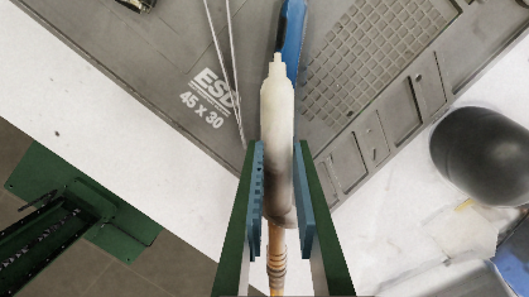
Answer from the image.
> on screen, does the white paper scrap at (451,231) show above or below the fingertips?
below
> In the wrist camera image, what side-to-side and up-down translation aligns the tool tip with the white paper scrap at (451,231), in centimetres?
right 16.6 centimetres; down 11.5 centimetres
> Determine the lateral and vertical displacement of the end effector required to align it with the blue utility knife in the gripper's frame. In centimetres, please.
right 0.9 centimetres; up 6.3 centimetres
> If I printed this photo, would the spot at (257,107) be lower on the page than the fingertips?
no
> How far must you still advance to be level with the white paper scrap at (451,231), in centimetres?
approximately 2.8 centimetres
